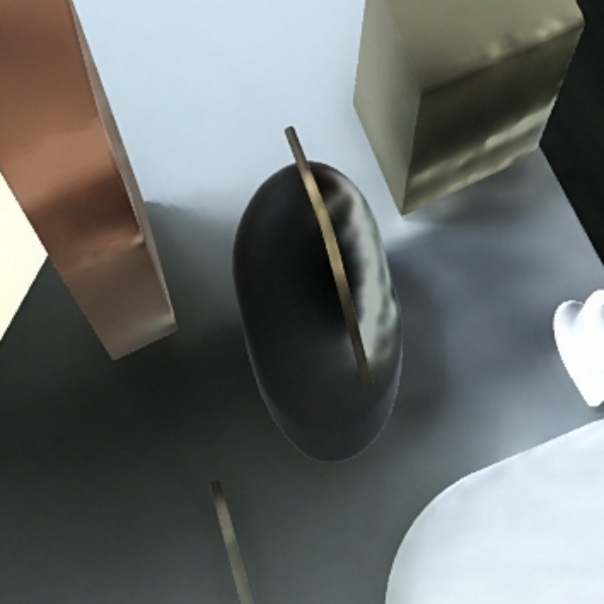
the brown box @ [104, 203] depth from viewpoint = 22 cm.
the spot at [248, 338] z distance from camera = 26 cm.
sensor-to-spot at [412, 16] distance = 27 cm.
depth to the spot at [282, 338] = 25 cm.
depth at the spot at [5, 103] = 20 cm.
